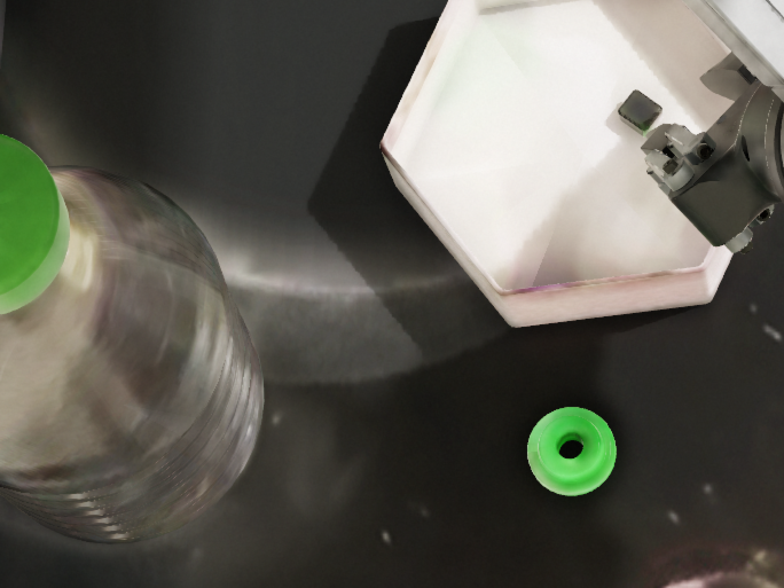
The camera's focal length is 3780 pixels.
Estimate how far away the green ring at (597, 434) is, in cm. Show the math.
Physical size ~ 3.2 cm
Edges: (541, 482), (602, 420)
Apparent size = sqrt((602 - 541)**2 + (482 - 420)**2) = 87 px
Depth = focal length * physical size / apparent size = 3780 * 3.2 / 87 = 139.0 cm
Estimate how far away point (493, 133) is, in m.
1.445
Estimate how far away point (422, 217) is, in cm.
143.5
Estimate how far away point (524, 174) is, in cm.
143.9
